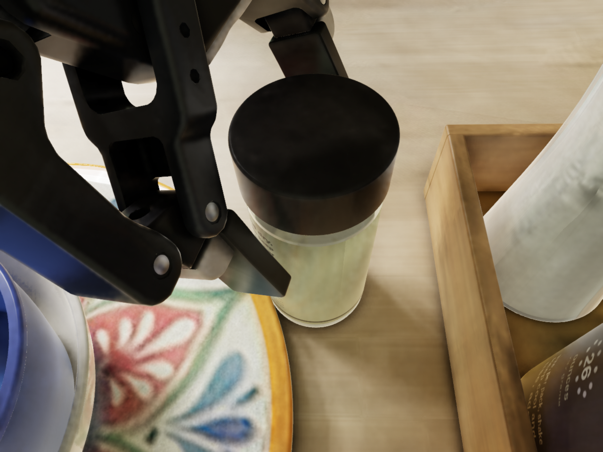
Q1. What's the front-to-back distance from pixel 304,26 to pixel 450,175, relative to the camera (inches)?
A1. 1.7in

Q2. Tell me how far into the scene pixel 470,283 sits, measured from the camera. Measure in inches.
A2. 6.6in

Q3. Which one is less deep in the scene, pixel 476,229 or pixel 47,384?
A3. Pixel 47,384

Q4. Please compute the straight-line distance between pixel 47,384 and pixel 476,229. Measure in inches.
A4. 6.3in

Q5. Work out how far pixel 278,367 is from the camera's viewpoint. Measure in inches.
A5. 7.1in

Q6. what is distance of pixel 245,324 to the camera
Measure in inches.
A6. 7.6in

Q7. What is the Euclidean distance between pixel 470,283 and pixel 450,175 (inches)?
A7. 2.0in

